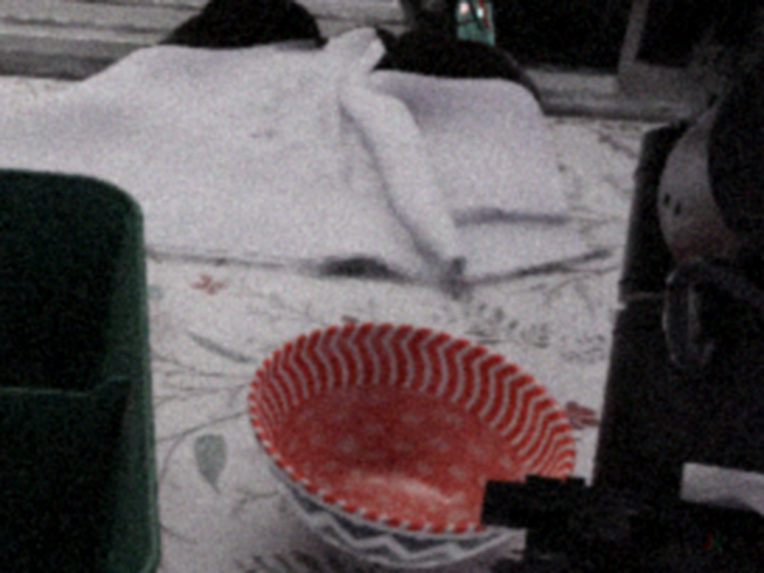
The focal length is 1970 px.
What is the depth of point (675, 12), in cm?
54.8
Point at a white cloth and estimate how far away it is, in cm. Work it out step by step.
Location: (257, 74)
Opposite edges: (21, 103), (555, 157)
Span in the image = sqrt((555 - 21)**2 + (157 - 103)**2) = 537 px
Physical span ~ 26.3 cm
Depth = focal length * physical span / span in the image = 1970 * 26.3 / 537 = 96.5 cm
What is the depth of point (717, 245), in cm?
48.4
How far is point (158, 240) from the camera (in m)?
0.87
